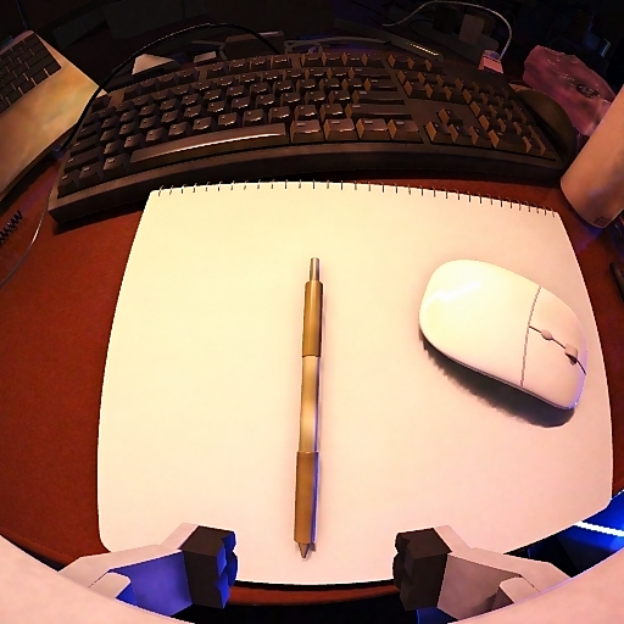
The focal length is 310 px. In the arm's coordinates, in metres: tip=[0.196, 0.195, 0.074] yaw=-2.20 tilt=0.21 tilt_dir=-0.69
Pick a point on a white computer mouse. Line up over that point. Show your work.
White computer mouse: at (507, 343)
Going straight down, the gripper lands at: (314, 516)
Error right in the picture: about 0.089 m
Error up in the picture: about 0.073 m
Picture right, in the arm's axes = (cos(yaw), sin(yaw)) = (cos(-2.20), sin(-2.20)) = (-0.589, -0.808)
Picture up, in the arm's axes = (-sin(yaw), cos(yaw)) = (0.808, -0.589)
Move = error right * picture right + error up * picture up = 0.089 * (-0.589, -0.808) + 0.073 * (0.808, -0.589) = (0.007, -0.115) m
New position = tip + move = (0.196, 0.195) + (0.007, -0.115) = (0.203, 0.080) m
Distance to move = sqrt(0.007^2 + (-0.115)^2) = 0.115 m
Already lined up (within 0.02 m)? 0.115 >= 0.02, so no
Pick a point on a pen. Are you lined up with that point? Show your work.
Pen: at (307, 434)
Going straight down, the gripper lands at: (314, 516)
Error right in the picture: about -0.003 m
Error up in the picture: about 0.037 m
Picture right, in the arm's axes = (cos(yaw), sin(yaw)) = (cos(-2.20), sin(-2.20)) = (-0.589, -0.808)
Picture up, in the arm's axes = (-sin(yaw), cos(yaw)) = (0.808, -0.589)
Move = error right * picture right + error up * picture up = -0.003 * (-0.589, -0.808) + 0.037 * (0.808, -0.589) = (0.032, -0.019) m
New position = tip + move = (0.196, 0.195) + (0.032, -0.019) = (0.228, 0.176) m
Distance to move = sqrt(0.032^2 + (-0.019)^2) = 0.037 m
Lined up (within 0.02 m)? 0.037 >= 0.02, so no
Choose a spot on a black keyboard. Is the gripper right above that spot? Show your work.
Black keyboard: at (428, 122)
Going straight down, the gripper lands at: (314, 516)
Error right in the picture: about 0.085 m
Error up in the picture: about 0.251 m
Picture right, in the arm's axes = (cos(yaw), sin(yaw)) = (cos(-2.20), sin(-2.20)) = (-0.589, -0.808)
Picture up, in the arm's axes = (-sin(yaw), cos(yaw)) = (0.808, -0.589)
Move = error right * picture right + error up * picture up = 0.085 * (-0.589, -0.808) + 0.251 * (0.808, -0.589) = (0.153, -0.217) m
New position = tip + move = (0.196, 0.195) + (0.153, -0.217) = (0.349, -0.022) m
Distance to move = sqrt(0.153^2 + (-0.217)^2) = 0.266 m
Lined up (within 0.02 m)? 0.266 >= 0.02, so no
